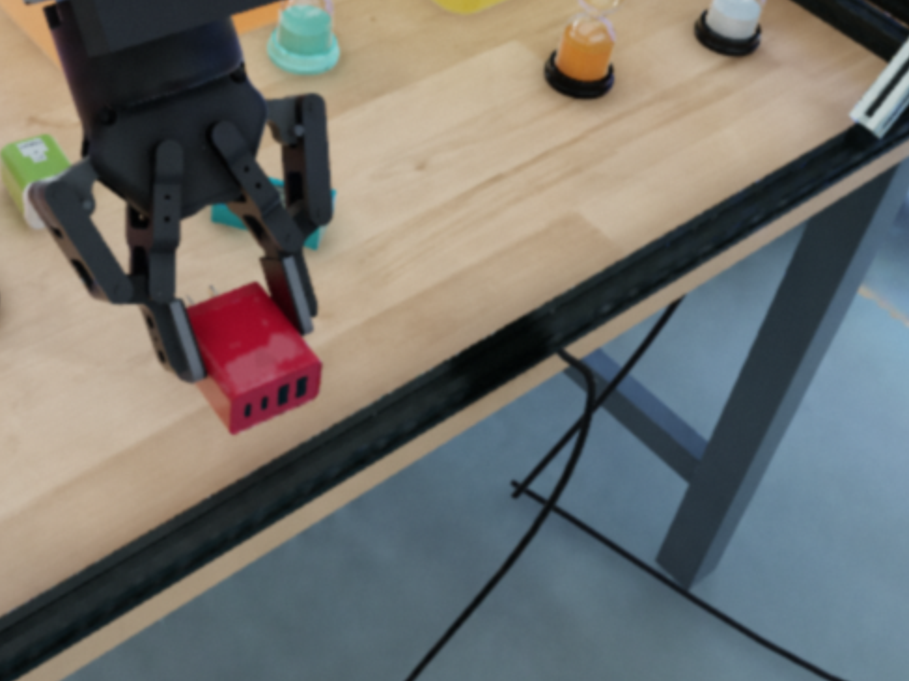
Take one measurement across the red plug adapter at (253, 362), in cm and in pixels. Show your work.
True size: about 6.2 cm
Opposite edges: (222, 292), (277, 415)
Size in the image = sqrt((277 - 222)^2 + (415 - 292)^2) = 135 px
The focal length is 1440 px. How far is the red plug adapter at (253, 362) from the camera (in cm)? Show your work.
Distance = focal length * true size / size in the image = 1440 * 6.2 / 135 = 66.1 cm
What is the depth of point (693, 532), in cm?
152.8
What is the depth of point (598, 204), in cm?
85.2
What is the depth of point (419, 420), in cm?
70.1
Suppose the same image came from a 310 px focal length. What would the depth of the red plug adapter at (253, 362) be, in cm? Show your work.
Distance = focal length * true size / size in the image = 310 * 6.2 / 135 = 14.2 cm
